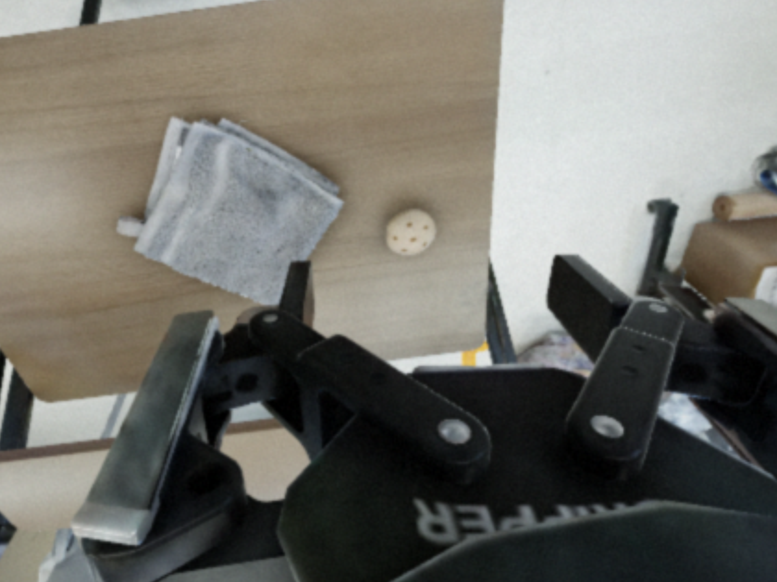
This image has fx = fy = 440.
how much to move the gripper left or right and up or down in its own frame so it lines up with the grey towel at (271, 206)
108 mm left / 66 mm down.
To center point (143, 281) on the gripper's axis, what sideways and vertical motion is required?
271 mm left / 168 mm down.
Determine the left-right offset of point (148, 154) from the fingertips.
228 mm left.
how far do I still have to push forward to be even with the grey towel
288 mm.
